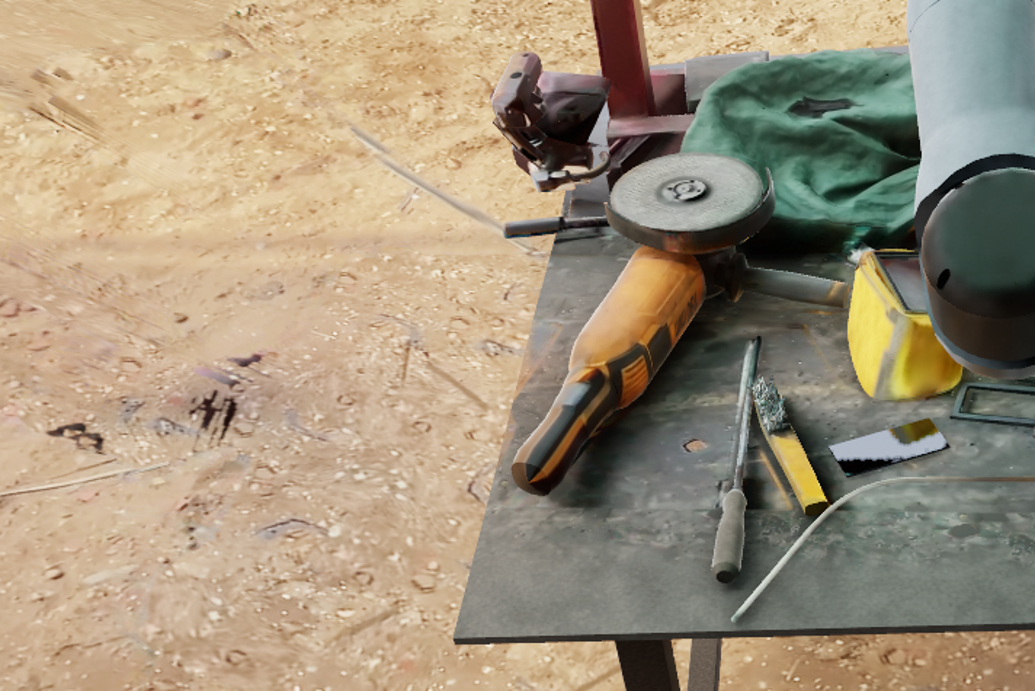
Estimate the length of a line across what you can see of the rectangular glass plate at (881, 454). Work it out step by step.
Actual size ≈ 11.0 cm
Opposite edges: (837, 462), (940, 432)
Size in the image = √((940 - 837)² + (462 - 432)²) = 107 px
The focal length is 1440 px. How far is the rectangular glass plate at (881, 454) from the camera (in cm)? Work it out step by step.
Depth = focal length × actual size / size in the image = 1440 × 11.0 / 107 = 148.0 cm
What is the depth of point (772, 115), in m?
1.752
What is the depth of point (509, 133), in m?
1.778
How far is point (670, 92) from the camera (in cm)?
191.1
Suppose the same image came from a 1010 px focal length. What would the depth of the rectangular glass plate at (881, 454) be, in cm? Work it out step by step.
Depth = focal length × actual size / size in the image = 1010 × 11.0 / 107 = 103.8 cm
